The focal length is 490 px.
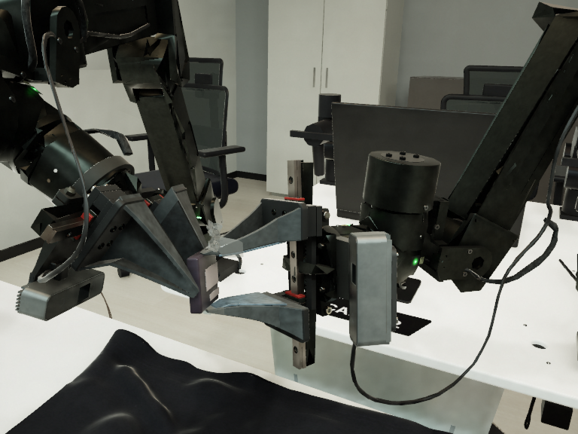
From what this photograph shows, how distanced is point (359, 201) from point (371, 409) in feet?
1.994

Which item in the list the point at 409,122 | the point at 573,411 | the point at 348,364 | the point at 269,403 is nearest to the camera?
the point at 269,403

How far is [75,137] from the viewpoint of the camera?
1.165 ft

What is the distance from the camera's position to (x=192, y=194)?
0.754 metres

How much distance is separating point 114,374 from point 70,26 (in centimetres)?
36.4

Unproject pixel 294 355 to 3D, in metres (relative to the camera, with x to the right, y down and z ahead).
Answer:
(0.005, 0.115, 0.412)

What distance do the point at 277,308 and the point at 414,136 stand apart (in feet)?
2.163

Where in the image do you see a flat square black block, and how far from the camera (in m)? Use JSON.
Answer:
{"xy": [205, 264], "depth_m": 0.354}

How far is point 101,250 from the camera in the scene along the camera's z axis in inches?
13.12

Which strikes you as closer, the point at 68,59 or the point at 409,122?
the point at 68,59

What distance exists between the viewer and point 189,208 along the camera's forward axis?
0.393 metres

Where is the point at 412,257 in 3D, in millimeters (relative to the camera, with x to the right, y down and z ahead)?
(110, 36, 439)

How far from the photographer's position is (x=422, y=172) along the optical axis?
407 millimetres

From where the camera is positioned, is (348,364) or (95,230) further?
(348,364)

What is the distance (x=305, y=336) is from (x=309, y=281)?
0.043 meters

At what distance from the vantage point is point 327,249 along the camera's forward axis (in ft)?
1.290

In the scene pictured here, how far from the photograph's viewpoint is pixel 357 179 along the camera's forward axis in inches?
41.41

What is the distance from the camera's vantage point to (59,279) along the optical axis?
0.375 metres
